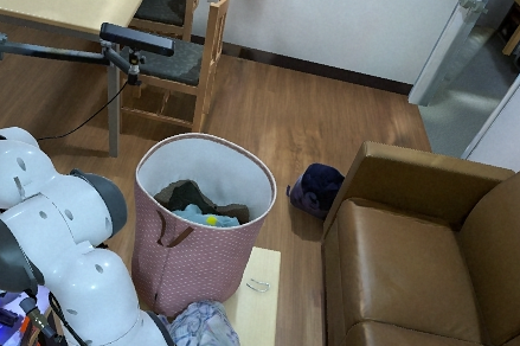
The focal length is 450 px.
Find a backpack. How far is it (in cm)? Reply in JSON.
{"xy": [319, 186], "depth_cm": 214.7}
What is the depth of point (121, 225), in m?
0.70
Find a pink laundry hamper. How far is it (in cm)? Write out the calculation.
Position in the image: (203, 269)
Opposite edges: (153, 310), (224, 139)
Size in the image = √((224 − 153)² + (310 − 139)²) = 185 px
Actual size ≈ 56.5 cm
Depth = focal length × actual size ÷ size in the image = 450 × 56.5 ÷ 185 = 137.4 cm
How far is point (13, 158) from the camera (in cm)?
64.6
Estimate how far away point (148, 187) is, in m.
1.36
